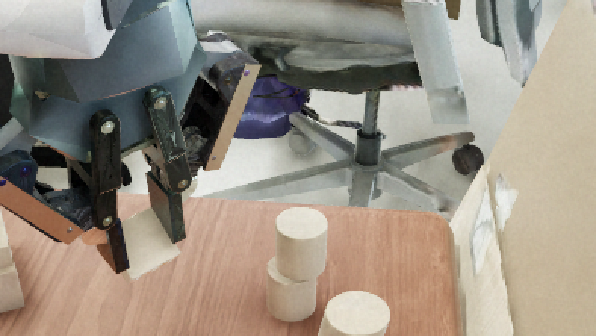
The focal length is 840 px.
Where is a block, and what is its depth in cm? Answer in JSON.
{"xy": [152, 253], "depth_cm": 43.3}
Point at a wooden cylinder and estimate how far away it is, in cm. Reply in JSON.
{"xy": [342, 318], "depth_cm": 40.2}
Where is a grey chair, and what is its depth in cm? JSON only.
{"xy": [304, 28], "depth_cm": 125.4}
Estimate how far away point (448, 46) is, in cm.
121.8
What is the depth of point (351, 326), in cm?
39.9
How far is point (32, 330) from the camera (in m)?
0.47
